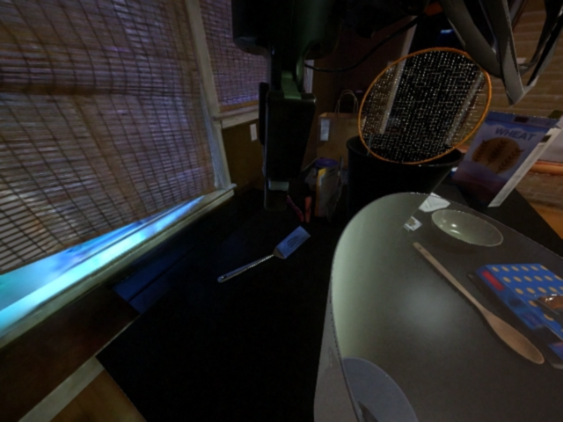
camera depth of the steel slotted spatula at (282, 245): 56.9 cm.
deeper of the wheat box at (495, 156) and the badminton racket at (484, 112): The wheat box.
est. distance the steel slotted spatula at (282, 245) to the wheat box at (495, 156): 87.7 cm.
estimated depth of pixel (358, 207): 56.4 cm.
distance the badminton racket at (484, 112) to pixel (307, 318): 63.7 cm.
